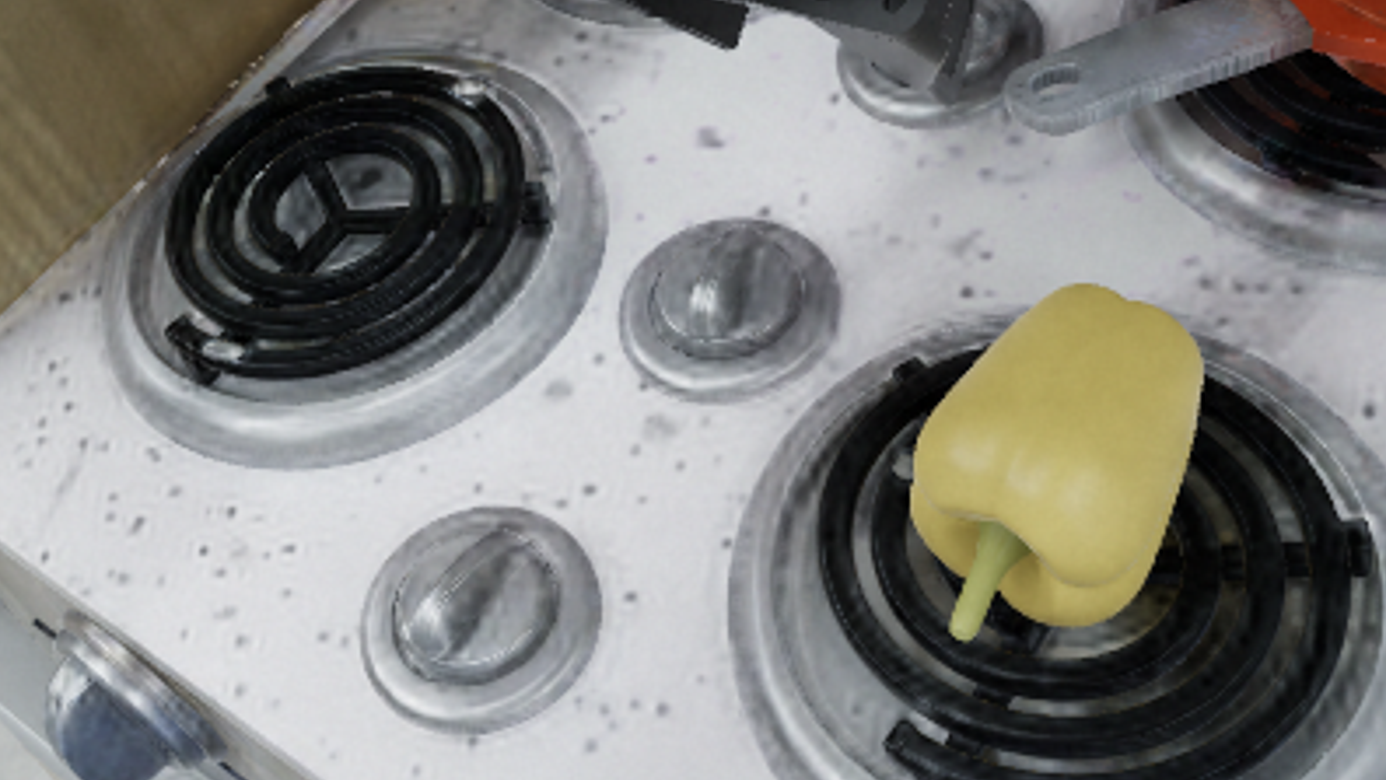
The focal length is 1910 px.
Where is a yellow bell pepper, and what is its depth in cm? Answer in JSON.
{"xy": [1027, 452], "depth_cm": 33.8}
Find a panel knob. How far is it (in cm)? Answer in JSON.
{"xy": [131, 732], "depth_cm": 48.8}
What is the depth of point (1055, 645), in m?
0.372
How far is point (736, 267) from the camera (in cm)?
44.4
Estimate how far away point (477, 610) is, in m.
0.405
